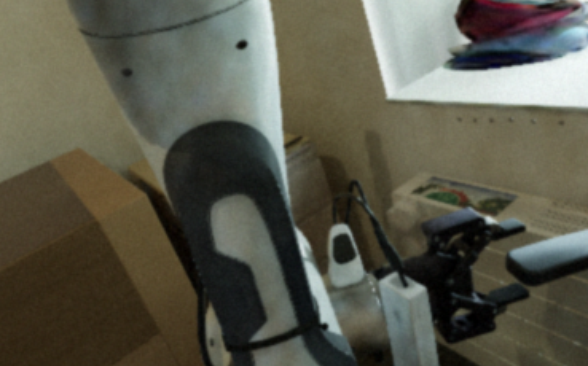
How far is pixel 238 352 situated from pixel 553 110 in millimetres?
689

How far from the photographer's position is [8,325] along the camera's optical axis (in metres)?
0.779

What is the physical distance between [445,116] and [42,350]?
879mm

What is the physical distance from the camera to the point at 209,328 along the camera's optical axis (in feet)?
1.426

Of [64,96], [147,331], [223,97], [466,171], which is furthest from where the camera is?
[64,96]

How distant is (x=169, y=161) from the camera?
0.238m

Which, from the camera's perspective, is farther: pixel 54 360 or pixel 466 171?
pixel 466 171

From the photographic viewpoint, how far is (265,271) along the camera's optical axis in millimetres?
269

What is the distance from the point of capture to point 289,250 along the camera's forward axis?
10.54 inches

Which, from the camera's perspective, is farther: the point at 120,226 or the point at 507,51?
the point at 507,51

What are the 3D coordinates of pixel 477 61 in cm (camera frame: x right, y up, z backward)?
(42.5, 28.4, -105.1)

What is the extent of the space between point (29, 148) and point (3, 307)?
0.786 meters

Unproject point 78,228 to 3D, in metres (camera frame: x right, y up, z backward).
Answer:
(-0.377, -0.078, -0.813)

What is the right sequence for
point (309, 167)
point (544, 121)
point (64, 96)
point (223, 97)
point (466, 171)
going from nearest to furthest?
point (223, 97), point (544, 121), point (466, 171), point (309, 167), point (64, 96)

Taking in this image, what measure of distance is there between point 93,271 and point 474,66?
35.73 inches

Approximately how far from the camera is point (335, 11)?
1.062 meters

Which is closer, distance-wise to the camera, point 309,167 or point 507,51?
point 507,51

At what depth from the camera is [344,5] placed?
102.7cm

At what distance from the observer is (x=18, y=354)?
0.795 meters

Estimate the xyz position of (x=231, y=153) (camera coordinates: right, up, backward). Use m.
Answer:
(-0.032, 0.015, -0.235)

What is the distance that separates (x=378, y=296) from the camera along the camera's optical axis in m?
0.462

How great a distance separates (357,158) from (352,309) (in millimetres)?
874

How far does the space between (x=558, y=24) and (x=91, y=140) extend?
4.475ft
